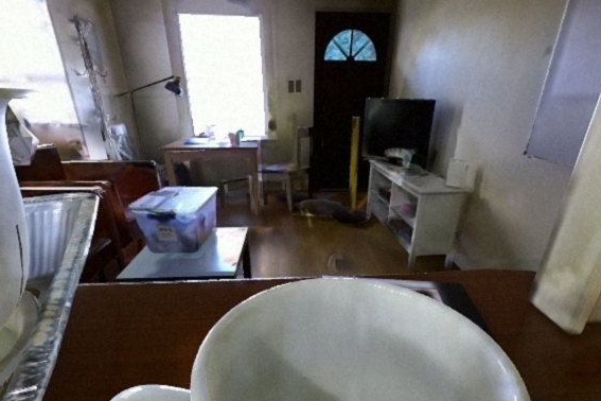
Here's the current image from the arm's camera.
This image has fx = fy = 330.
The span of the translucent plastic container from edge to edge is 47 centimeters.
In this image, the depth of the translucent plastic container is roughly 165 centimeters.
